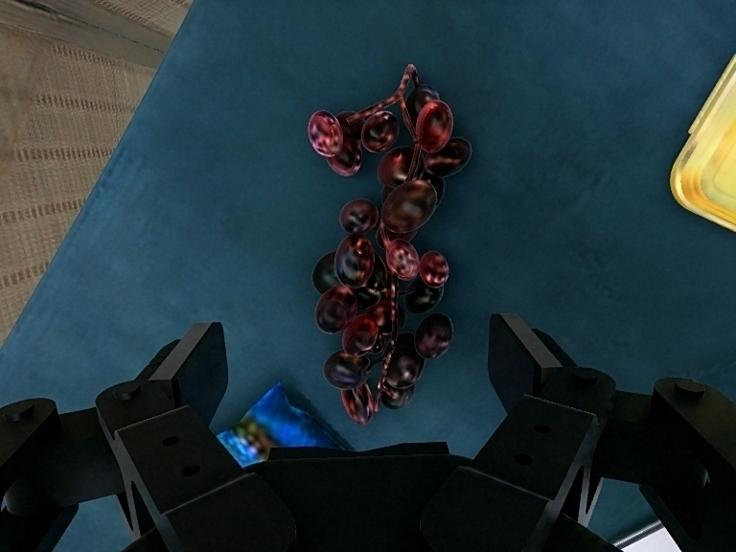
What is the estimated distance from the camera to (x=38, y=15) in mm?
583

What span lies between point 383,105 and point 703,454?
0.14 meters

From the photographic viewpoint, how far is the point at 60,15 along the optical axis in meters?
0.62

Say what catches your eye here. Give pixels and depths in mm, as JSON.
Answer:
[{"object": "dark red grapes", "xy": [407, 171], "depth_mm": 199}]

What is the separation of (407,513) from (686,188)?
0.20 m

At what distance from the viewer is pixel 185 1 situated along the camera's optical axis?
743mm

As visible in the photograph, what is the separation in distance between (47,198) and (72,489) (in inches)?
23.46

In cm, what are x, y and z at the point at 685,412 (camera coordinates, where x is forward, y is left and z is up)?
(9.2, -5.8, -2.5)

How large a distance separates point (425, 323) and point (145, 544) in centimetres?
15.9

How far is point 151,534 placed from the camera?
0.225 feet

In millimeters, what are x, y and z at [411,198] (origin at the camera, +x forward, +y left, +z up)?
(183, -16, 28)

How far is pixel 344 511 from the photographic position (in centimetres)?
7.1

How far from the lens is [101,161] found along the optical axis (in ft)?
2.25

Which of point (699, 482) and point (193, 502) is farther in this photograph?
point (699, 482)

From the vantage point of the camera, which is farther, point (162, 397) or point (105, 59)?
point (105, 59)

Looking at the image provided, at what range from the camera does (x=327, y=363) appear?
0.22 metres

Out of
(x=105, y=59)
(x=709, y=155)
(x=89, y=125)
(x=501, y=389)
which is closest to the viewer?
(x=501, y=389)

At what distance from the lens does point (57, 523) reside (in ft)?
0.32
